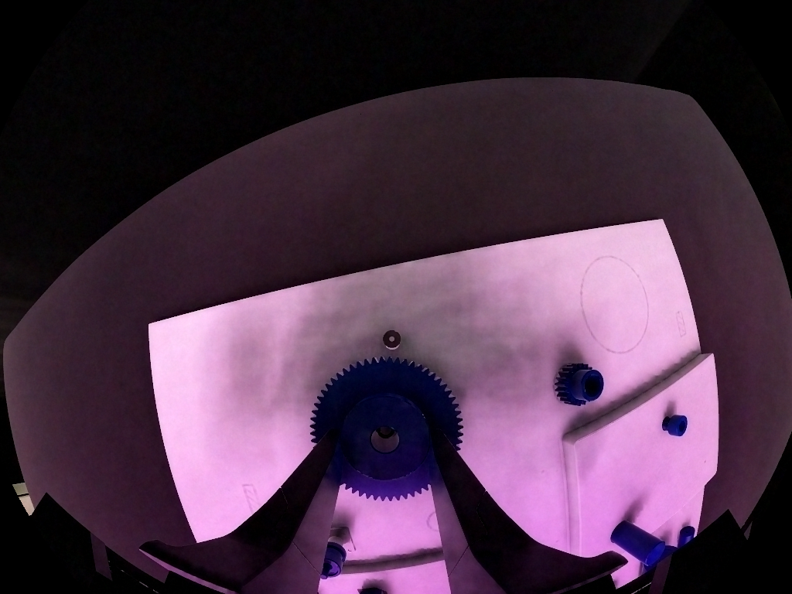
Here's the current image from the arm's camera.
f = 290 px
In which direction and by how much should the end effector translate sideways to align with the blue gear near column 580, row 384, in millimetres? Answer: I'd say 94 millimetres right.
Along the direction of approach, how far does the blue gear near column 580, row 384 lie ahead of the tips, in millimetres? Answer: 17 millimetres forward.
